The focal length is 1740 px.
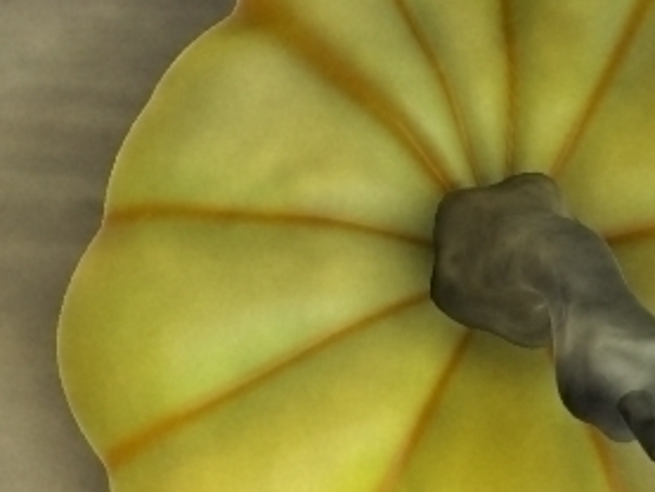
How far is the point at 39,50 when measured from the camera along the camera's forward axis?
12.21 inches

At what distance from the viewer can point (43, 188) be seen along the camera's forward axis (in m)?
0.30

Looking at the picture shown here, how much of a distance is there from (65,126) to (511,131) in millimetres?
95

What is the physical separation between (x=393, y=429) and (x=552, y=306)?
1.45 inches

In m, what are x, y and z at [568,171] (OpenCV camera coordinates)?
(0.034, -0.010, 0.247)

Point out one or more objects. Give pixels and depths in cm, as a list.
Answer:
- yellow pumpkin [377,360]: 23.4 cm

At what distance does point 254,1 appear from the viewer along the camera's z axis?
261 mm

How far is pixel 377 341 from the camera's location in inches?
9.28

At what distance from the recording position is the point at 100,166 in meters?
0.31

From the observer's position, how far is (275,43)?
9.89 inches

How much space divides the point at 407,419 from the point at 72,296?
0.176 ft

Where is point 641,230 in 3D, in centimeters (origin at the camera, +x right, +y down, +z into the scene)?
(4.4, -0.2, 24.5)

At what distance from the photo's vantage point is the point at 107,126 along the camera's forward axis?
30.8 cm

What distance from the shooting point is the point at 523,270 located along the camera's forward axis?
0.713 feet

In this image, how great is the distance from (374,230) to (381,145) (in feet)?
0.04
